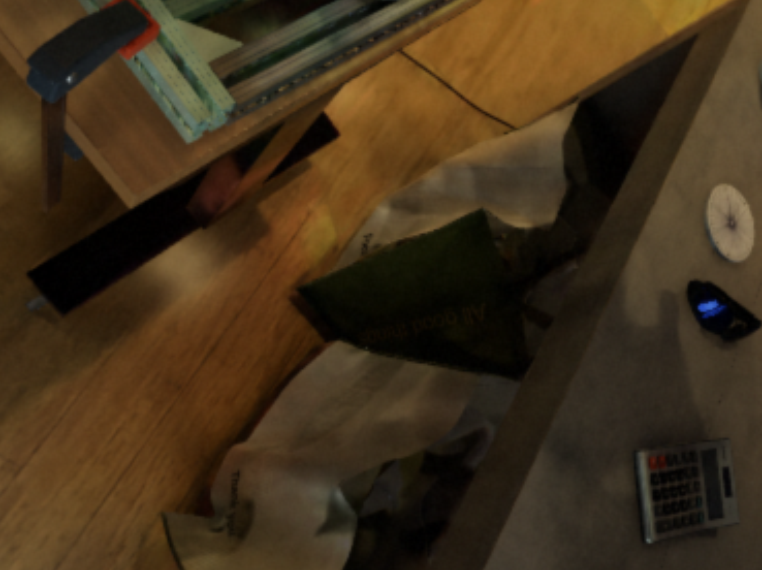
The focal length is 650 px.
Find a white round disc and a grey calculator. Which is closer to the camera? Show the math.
White round disc: pixel (738, 236), depth ≈ 87.0 cm
Grey calculator: pixel (665, 492), depth ≈ 72.7 cm
Compare the depths: 72.7 < 87.0
Answer: grey calculator
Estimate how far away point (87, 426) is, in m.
1.116
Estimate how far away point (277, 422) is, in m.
1.228
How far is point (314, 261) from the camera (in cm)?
137.5
